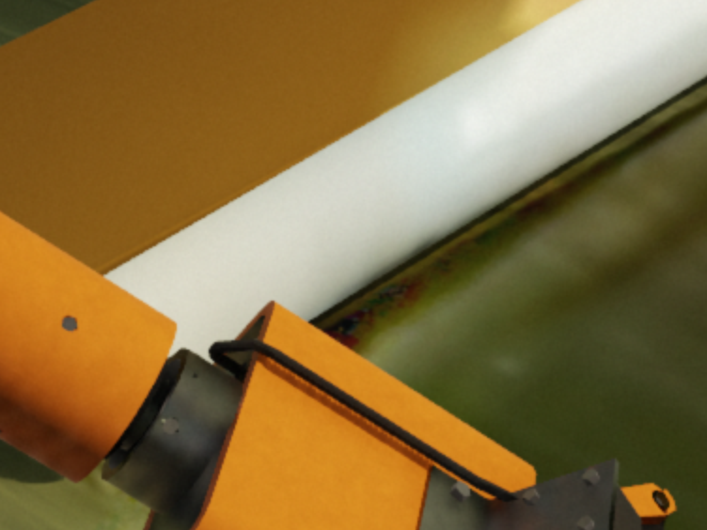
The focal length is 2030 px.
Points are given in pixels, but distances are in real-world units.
Between the point at 17,329 and the point at 685,62, what's the distance?
approx. 612 mm
Please report the distance between the lens and the point at 416,83.
approx. 1012 mm
Need depth of the point at 685,62 from the camera.
approx. 996 mm
Is the point at 17,329 set back farther from the camera than the point at 324,14? True or false?
false
distance from camera to the point at 121,40?
approx. 1130 mm
Tell me if the point at 628,123 is nearer to the camera than 530 mm. True or false?
false
Q: distance between the point at 324,14 and the point at 183,425?
approx. 664 mm
How far are the point at 628,123 and the point at 416,83 from each other?
approx. 108 mm
